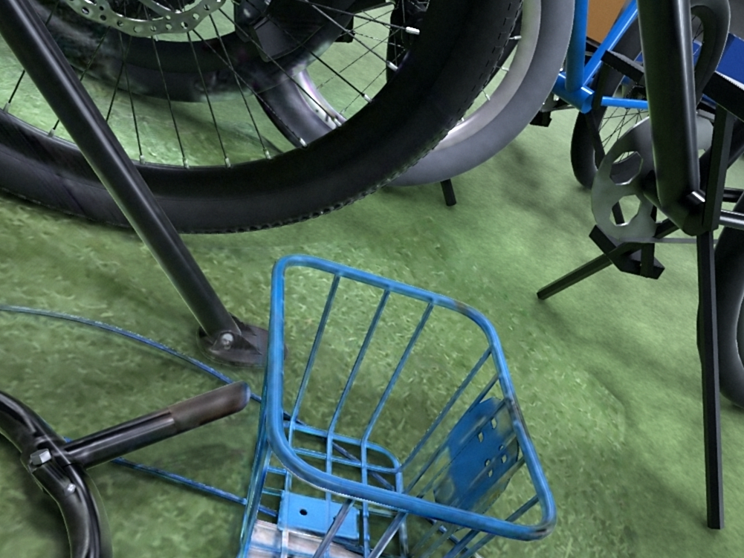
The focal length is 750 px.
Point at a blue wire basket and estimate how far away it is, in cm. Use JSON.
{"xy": [450, 482], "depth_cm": 59.1}
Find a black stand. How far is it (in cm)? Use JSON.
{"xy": [61, 86], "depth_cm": 52.1}
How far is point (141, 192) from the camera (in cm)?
59.2
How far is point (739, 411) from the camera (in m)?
1.13
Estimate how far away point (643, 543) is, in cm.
76.3
